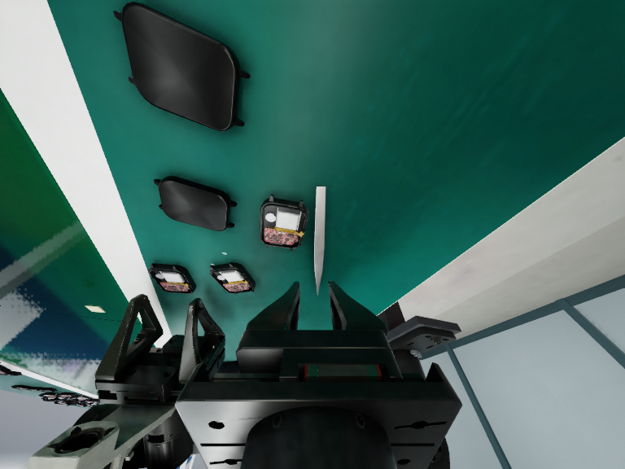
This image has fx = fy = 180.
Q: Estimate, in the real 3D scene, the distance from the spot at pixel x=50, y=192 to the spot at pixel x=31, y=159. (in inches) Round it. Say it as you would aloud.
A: One inch.
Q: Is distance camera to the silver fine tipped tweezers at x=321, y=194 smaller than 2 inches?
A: No.
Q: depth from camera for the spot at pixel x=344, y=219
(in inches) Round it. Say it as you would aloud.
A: Six inches.
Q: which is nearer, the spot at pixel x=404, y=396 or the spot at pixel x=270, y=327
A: The spot at pixel x=404, y=396.
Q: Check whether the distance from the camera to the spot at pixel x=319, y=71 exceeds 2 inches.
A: Yes.
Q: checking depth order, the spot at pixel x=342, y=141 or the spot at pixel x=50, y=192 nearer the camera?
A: The spot at pixel x=342, y=141.
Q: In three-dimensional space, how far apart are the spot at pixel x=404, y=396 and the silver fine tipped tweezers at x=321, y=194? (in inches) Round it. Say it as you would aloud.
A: Five inches.
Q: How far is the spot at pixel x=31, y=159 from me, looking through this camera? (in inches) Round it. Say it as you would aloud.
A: Five inches.
